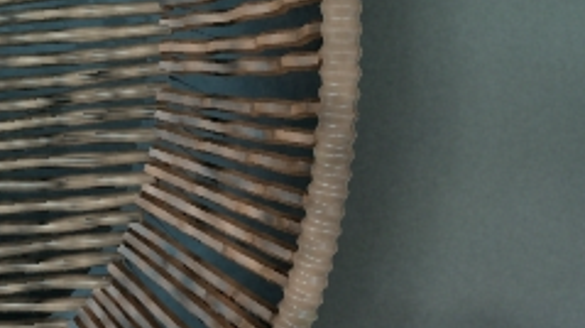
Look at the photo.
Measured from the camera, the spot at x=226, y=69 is 20cm away.
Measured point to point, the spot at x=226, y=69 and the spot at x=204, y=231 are 3cm apart.
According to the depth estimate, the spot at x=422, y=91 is 21cm from the camera.
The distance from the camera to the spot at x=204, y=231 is 20cm.
